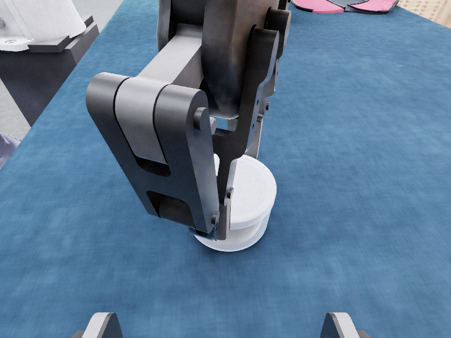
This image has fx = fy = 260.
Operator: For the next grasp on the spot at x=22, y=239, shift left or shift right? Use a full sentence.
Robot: The spot at x=22, y=239 lies to the gripper's left.
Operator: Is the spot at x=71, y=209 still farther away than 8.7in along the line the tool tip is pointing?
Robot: No
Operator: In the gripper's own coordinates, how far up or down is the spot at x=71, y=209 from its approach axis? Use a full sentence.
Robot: The gripper's vertical error to the spot at x=71, y=209, expressed in its own frame, is 0.5in down.
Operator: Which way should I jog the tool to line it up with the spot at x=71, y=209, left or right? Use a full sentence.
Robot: Relative to my fingers, the spot at x=71, y=209 is on my left.
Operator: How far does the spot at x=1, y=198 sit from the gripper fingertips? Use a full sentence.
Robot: The straight-line distance between the gripper tips and the spot at x=1, y=198 is 7.8in.
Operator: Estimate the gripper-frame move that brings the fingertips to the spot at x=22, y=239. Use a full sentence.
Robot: The TCP reaches the spot at x=22, y=239 after a tool-frame translation of 5.4in left, 0.8in down and 2.6in forward.
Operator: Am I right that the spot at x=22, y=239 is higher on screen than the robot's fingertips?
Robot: Yes.
